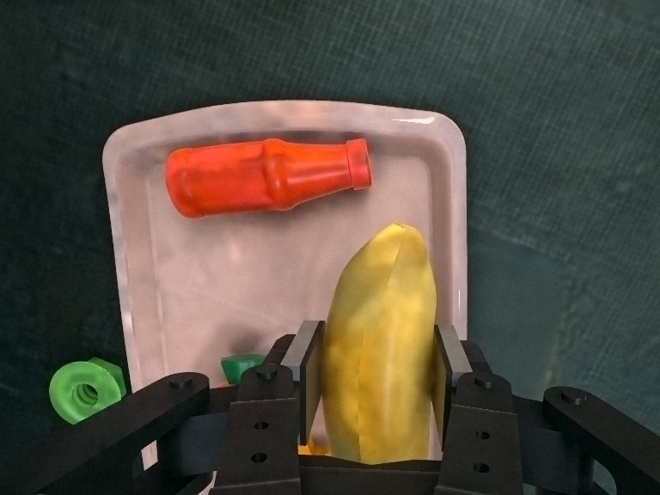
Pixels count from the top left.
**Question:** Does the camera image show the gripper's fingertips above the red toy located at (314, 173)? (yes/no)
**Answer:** no

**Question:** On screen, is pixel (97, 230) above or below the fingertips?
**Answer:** above

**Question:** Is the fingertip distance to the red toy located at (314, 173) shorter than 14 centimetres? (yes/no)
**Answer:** yes

